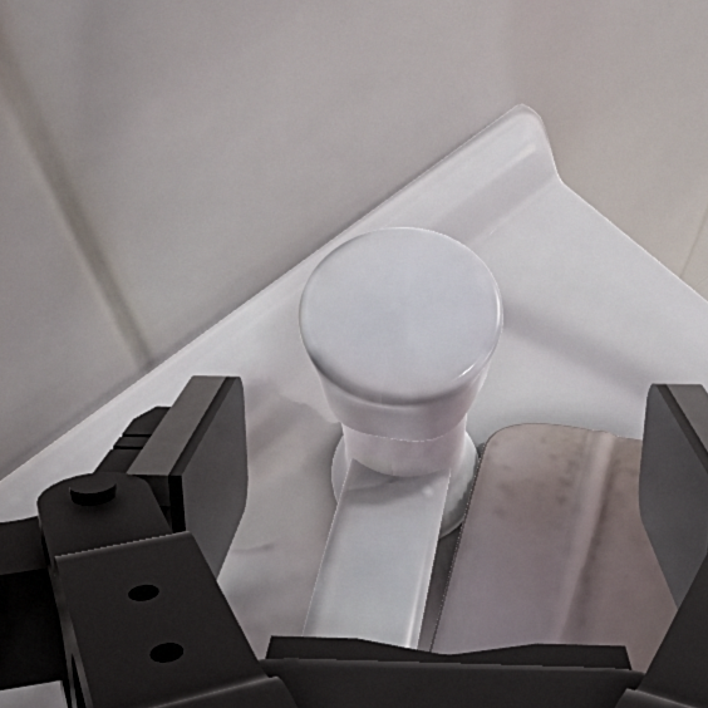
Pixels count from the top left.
**Depth of point (176, 703) from the viewer? Answer in a sentence.**
In this image, the depth of point (176, 703) is roughly 6.9 cm.

**Depth of the white tap knob near (407, 288) from the viewer? Answer in a sentence.**
In this image, the depth of the white tap knob near (407, 288) is roughly 20.2 cm.

**Depth of point (232, 455) from the viewer? Answer in a sentence.**
In this image, the depth of point (232, 455) is roughly 14.9 cm.

